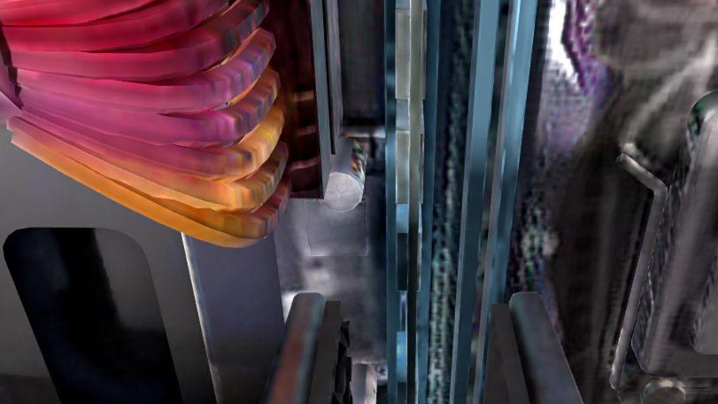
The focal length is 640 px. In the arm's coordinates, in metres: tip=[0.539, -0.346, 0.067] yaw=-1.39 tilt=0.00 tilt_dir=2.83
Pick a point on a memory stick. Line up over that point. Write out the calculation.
Memory stick: at (409, 14)
Going straight down, the gripper lands at: (414, 261)
Error right in the image: about -0.002 m
Error up in the image: about 0.046 m
Image right, in the arm's axes = (cos(yaw), sin(yaw)) = (cos(-1.39), sin(-1.39)) = (0.180, -0.984)
Image up, in the arm's axes = (-sin(yaw), cos(yaw)) = (0.984, 0.180)
Move = error right * image right + error up * image up = -0.002 * (0.180, -0.984) + 0.046 * (0.984, 0.180) = (0.045, 0.010) m
Goal = tip + move = (0.539, -0.346) + (0.045, 0.010) = (0.584, -0.336) m
Distance to move = sqrt(0.045^2 + 0.010^2) = 0.046 m
Lined up before the move (within 0.02 m)? 0.046 >= 0.02, so no
